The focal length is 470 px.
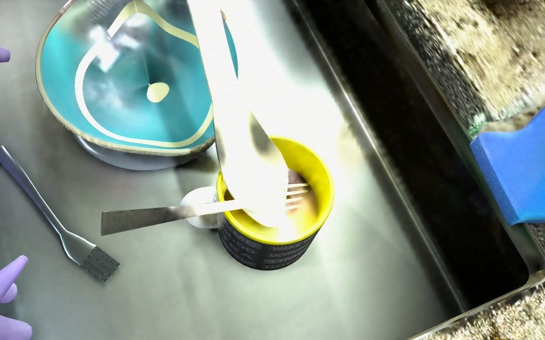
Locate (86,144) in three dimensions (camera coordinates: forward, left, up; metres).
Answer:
(0.432, 0.171, 0.023)

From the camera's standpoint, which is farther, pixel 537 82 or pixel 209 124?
pixel 209 124

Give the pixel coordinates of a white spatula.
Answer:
(239, 144)

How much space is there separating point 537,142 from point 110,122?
347 mm

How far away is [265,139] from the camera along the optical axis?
1.155ft

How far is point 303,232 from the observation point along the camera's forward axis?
0.332 metres

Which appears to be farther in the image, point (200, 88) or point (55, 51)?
point (200, 88)

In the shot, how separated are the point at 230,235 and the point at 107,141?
0.141 meters

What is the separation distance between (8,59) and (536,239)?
398mm

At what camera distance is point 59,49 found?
1.365 ft

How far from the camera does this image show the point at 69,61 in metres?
0.429

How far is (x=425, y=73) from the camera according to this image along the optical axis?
34.3 centimetres

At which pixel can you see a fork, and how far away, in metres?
(80,244), 0.396 metres

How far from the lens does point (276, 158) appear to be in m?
0.358

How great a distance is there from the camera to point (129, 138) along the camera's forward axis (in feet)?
1.397

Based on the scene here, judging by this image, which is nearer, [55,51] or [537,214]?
[537,214]

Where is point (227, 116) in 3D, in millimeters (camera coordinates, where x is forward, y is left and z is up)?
(340, 32, 39)

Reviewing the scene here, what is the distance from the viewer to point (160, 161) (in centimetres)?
43.5

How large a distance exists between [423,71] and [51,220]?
1.064ft
